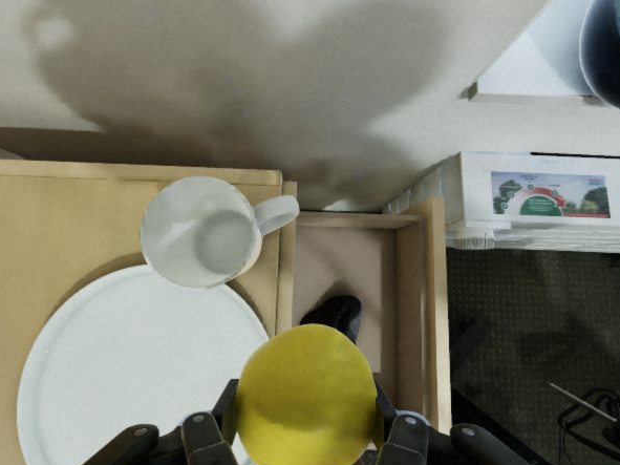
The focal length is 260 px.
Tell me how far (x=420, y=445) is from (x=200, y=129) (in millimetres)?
460

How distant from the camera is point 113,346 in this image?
27.3 cm

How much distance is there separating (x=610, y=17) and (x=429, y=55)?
0.512 ft

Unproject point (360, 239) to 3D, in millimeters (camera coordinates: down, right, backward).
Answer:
(14, 93, -488)

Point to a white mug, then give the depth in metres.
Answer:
(198, 227), 0.288 metres

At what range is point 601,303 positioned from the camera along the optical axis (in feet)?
3.47

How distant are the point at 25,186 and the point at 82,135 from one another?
0.20m

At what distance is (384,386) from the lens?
1.507ft

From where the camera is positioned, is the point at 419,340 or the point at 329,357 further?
the point at 419,340

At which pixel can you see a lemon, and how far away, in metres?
[298,404], 0.105 metres

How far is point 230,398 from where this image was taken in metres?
0.12

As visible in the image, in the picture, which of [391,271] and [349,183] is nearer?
[391,271]

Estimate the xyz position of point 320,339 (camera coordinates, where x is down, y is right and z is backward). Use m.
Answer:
(0.052, 0.005, -0.125)

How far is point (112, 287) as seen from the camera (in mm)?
279

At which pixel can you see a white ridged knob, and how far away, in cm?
(469, 241), 47.0 cm

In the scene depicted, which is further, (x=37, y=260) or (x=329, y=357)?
(x=37, y=260)

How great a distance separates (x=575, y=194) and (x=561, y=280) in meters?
0.84

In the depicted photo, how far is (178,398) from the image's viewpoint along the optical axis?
0.887 ft

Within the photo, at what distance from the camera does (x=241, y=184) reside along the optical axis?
1.026 ft

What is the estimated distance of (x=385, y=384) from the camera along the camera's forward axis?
18.10 inches
